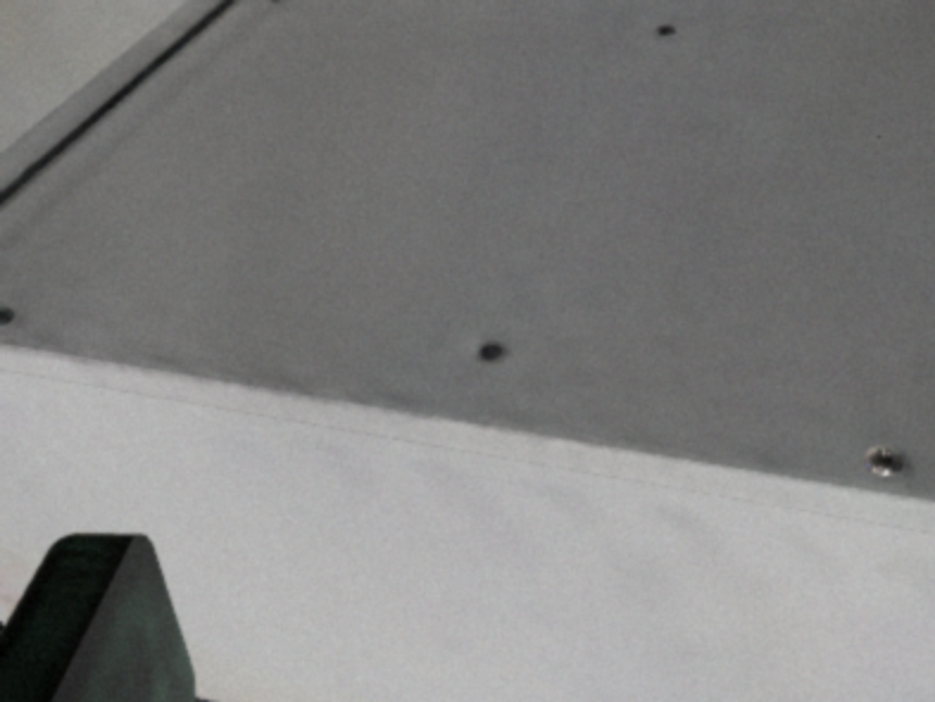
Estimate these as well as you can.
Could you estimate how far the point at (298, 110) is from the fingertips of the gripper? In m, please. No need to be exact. 0.25 meters
